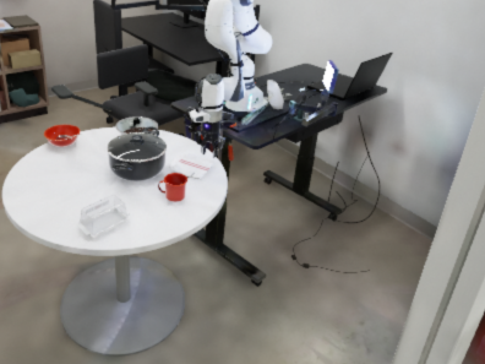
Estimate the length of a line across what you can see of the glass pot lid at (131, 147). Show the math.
Actual size ≈ 24.2 cm
Endpoints: (107, 147), (166, 147)
Size in the image = 166 - 107 = 59 px
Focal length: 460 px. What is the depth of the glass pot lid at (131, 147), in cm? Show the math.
Depth = focal length * actual size / size in the image = 460 * 24.2 / 59 = 188.7 cm
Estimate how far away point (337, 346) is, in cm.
205.3
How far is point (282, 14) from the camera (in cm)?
336.9
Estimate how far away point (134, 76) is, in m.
3.488
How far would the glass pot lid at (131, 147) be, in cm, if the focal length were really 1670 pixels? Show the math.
Depth = focal length * actual size / size in the image = 1670 * 24.2 / 59 = 685.0 cm
